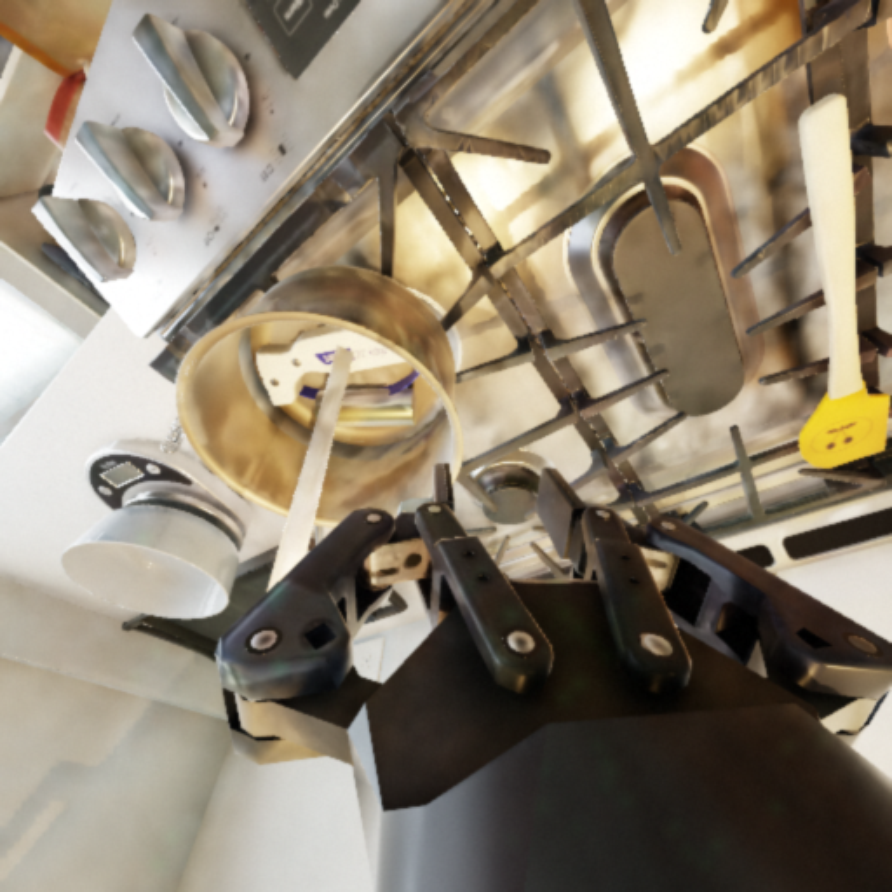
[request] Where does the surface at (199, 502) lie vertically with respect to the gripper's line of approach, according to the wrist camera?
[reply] Down: 152 mm
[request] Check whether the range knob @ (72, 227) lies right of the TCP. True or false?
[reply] False
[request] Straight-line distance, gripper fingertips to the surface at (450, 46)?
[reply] Approximately 250 mm
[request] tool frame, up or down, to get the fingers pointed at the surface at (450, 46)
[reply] Up
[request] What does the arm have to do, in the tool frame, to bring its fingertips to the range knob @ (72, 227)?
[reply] Left: 268 mm; up: 123 mm; forward: 162 mm
